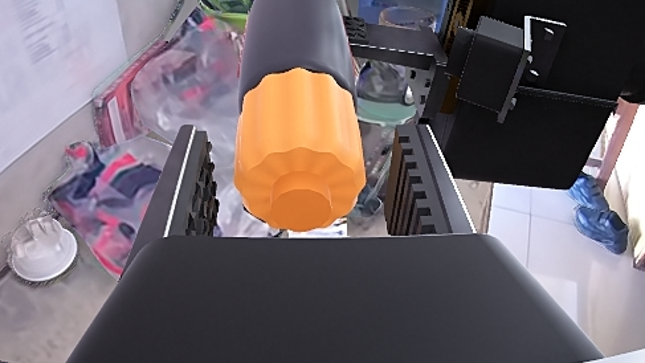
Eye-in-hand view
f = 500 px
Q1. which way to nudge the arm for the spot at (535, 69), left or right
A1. right

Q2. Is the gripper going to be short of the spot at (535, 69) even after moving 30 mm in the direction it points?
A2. yes

